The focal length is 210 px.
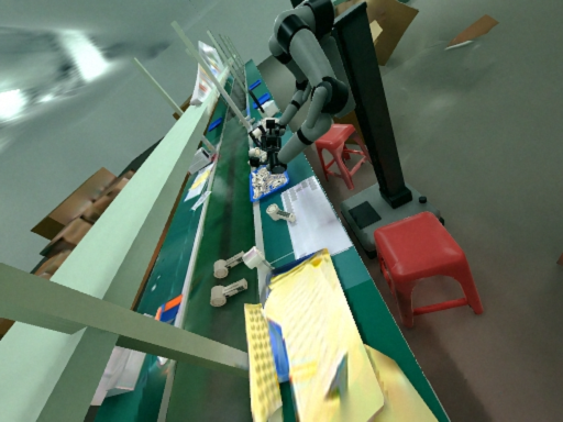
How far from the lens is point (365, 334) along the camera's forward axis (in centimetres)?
53.8

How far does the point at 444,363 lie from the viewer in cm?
94.3

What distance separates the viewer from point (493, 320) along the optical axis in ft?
3.117

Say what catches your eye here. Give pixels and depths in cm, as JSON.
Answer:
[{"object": "red plastic stool", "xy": [406, 244], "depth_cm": 89.1}, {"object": "white handheld fan", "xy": [275, 215], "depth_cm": 99.9}]

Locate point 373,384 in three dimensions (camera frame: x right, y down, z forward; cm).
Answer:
(18.8, 35.4, 43.2)

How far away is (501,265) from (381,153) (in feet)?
2.688

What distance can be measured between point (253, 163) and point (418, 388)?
855 millimetres

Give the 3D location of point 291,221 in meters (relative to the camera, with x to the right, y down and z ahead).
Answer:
(0.046, 0.046, 0.931)

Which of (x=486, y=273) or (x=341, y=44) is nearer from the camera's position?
(x=341, y=44)

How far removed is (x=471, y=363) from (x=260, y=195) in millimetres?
1232

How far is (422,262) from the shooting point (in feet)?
2.677

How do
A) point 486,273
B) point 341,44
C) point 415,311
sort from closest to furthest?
point 341,44 < point 415,311 < point 486,273

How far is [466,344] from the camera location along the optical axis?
945mm

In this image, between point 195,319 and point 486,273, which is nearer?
point 195,319

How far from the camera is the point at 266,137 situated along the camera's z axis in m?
1.057

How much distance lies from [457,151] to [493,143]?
0.637ft

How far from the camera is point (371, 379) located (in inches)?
17.24

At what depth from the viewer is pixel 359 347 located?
0.488m
